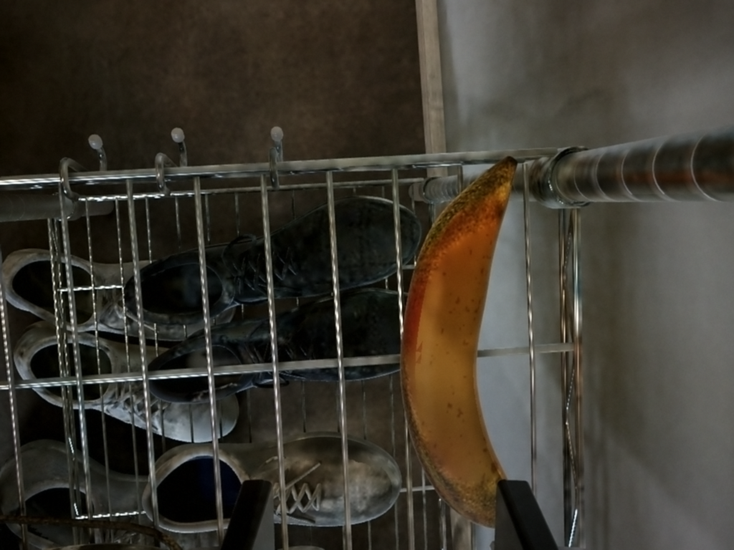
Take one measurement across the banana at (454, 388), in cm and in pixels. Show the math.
Real size ≈ 14.0 cm
Endpoints: (451, 507), (461, 192)
Apparent size = sqrt((461 - 451)^2 + (507 - 192)^2) = 315 px
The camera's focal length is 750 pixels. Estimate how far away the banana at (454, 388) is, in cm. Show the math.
Depth = focal length * real size / apparent size = 750 * 14.0 / 315 = 33.3 cm
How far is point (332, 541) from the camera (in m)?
0.961
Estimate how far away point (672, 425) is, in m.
0.350
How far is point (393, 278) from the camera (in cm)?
93.4
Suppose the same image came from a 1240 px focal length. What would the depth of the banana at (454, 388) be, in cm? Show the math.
Depth = focal length * real size / apparent size = 1240 * 14.0 / 315 = 55.1 cm
